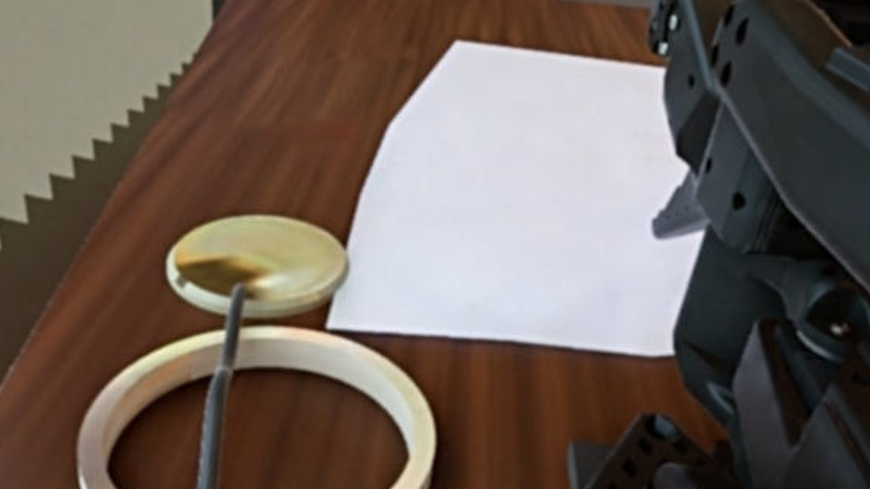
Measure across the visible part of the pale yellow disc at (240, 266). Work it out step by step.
True size ≈ 6.5 cm
Edge pixels: (167, 266), (350, 266)
Size in pixels = 350 − 167 = 183 px
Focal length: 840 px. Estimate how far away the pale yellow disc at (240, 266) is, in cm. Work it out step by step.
Depth = focal length × true size / size in pixels = 840 × 6.5 / 183 = 29.8 cm
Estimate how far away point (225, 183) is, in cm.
36.9
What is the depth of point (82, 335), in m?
0.266
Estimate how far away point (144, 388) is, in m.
0.238
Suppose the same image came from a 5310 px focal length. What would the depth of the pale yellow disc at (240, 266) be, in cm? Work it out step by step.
Depth = focal length × true size / size in pixels = 5310 × 6.5 / 183 = 188.6 cm
